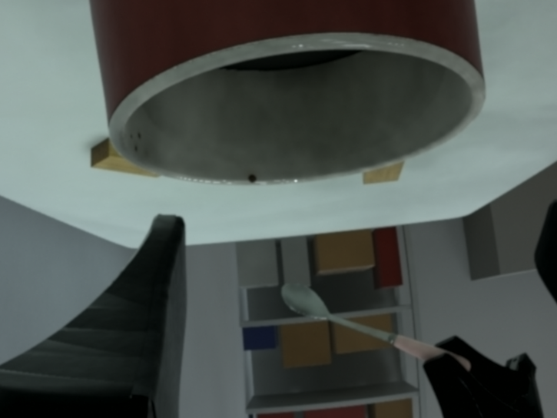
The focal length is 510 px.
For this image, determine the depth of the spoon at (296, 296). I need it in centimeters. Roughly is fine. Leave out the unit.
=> 38
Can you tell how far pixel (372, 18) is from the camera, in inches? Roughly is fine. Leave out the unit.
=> 3
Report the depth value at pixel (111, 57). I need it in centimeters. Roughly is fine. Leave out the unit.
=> 8
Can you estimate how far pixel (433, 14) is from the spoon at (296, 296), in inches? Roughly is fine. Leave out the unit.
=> 12
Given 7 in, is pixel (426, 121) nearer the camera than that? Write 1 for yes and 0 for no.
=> 1
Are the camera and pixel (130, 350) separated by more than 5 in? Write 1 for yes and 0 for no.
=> 0
